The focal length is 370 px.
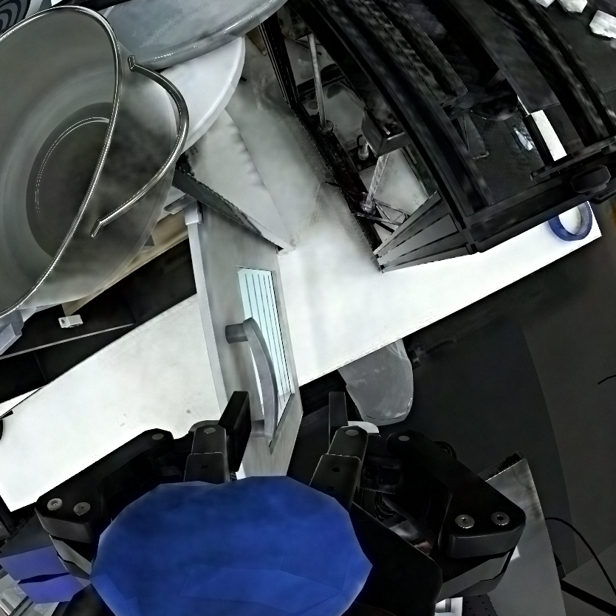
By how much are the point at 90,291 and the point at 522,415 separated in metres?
1.831

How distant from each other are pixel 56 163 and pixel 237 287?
19.7cm

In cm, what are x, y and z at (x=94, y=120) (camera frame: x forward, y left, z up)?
(13.8, 10.0, 9.1)

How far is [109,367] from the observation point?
71.0 cm

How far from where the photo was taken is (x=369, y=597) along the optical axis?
5.6 centimetres

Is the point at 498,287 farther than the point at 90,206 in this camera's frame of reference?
Yes

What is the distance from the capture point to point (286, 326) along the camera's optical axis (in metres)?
0.561

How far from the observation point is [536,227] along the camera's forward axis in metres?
0.611

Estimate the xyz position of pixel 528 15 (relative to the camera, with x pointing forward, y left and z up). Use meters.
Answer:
(0.133, -0.120, 0.168)

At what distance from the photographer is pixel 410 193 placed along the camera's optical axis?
631 mm

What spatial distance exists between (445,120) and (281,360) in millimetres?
402

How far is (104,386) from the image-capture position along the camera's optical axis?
71.6cm

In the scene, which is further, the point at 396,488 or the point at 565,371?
the point at 565,371

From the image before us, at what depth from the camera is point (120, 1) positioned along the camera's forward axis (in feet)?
0.380

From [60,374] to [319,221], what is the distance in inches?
23.94

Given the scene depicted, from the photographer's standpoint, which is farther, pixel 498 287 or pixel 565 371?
pixel 565 371

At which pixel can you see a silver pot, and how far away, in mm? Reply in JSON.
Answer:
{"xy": [60, 117], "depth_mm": 140}

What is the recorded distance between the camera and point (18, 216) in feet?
0.477
